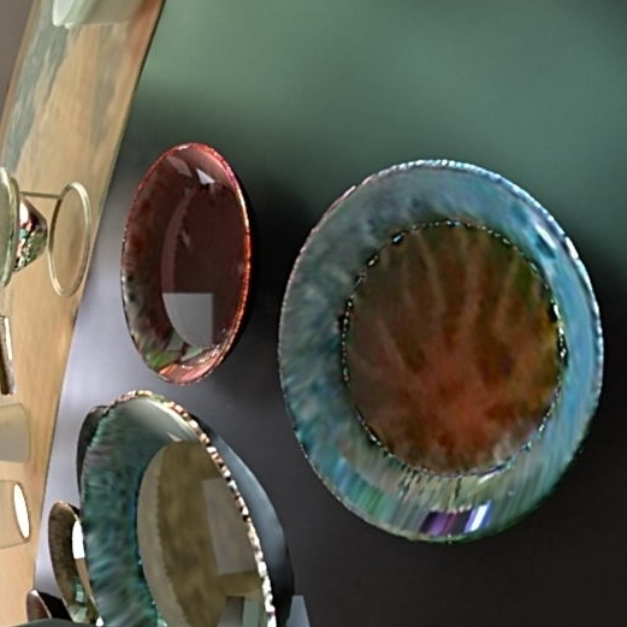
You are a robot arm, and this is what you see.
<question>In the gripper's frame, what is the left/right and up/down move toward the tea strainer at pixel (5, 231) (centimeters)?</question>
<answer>left 17.6 cm; up 11.0 cm</answer>
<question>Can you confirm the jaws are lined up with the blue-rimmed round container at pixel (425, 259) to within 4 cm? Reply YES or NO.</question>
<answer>NO</answer>
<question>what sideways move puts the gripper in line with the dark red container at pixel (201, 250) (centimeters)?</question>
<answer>left 2.4 cm</answer>
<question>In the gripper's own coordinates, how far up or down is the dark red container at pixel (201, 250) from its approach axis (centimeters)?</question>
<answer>up 8.4 cm</answer>
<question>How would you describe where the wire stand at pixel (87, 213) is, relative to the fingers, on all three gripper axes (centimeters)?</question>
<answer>left 11.0 cm; up 11.8 cm; forward 21.5 cm</answer>
